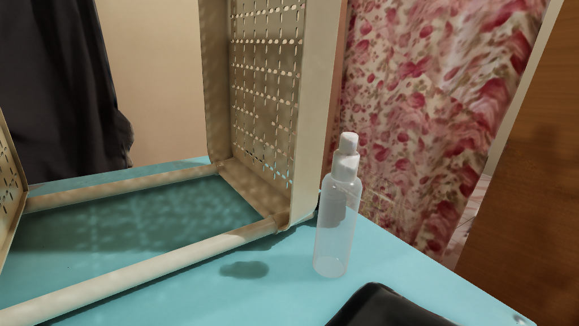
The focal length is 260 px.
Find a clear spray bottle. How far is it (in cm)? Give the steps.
Pixel: (341, 222)
Opposite edges: (317, 223), (355, 229)
Size in the image = sqrt((355 - 317)**2 + (229 - 223)**2) = 38 px
Real size ~ 3.6 cm
Depth = focal length * real size / size in the image = 260 * 3.6 / 38 = 24.6 cm
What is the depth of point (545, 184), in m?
0.724
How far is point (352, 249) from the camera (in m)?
0.306
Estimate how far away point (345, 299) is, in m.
0.243
